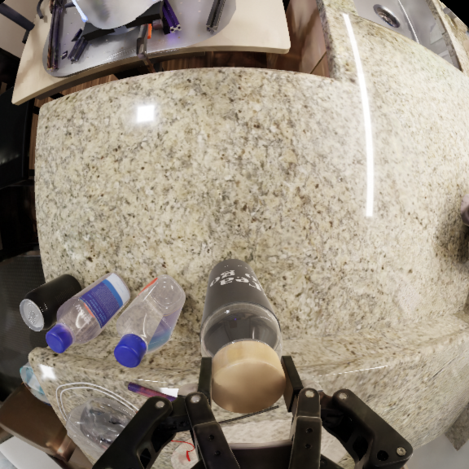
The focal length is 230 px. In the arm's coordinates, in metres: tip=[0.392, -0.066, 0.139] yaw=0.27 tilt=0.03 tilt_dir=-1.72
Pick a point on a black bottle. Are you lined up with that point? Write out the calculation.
Black bottle: at (226, 319)
Where the gripper would land: (234, 278)
Offset right in the picture ≈ -0.014 m
Offset up in the picture ≈ 0.029 m (as if seen from straight overhead; perspective puts the point's pixel below the landing spot)
Picture right, in the arm's axes = (cos(yaw), sin(yaw)) = (cos(0.27), sin(0.27)) = (0.964, 0.267)
Picture up, in the arm's axes = (-sin(yaw), cos(yaw)) = (-0.267, 0.964)
Move = offset right * picture right + offset up * picture up = -0.014 * (0.964, 0.267) + 0.029 * (-0.267, 0.964) = (-0.021, 0.024) m
New position = tip + move = (0.392, -0.066) + (-0.021, 0.024) = (0.371, -0.042) m
Length of the move = sqrt((-0.021)^2 + 0.024^2) = 0.032 m
Lined up (within 0.02 m)? 0.032 >= 0.02, so no
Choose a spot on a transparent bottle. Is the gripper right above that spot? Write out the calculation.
Transparent bottle: at (99, 298)
Where the gripper would land: (234, 278)
Offset right in the picture ≈ -0.187 m
Offset up in the picture ≈ -0.012 m
Picture right, in the arm's axes = (cos(yaw), sin(yaw)) = (cos(0.27), sin(0.27)) = (0.964, 0.267)
Picture up, in the arm's axes = (-sin(yaw), cos(yaw)) = (-0.267, 0.964)
Move = offset right * picture right + offset up * picture up = -0.187 * (0.964, 0.267) + (-0.012) * (-0.267, 0.964) = (-0.177, -0.061) m
New position = tip + move = (0.392, -0.066) + (-0.177, -0.061) = (0.215, -0.127) m
Length of the move = sqrt((-0.177)^2 + (-0.061)^2) = 0.187 m
Lined up (within 0.02 m)? 0.187 >= 0.02, so no
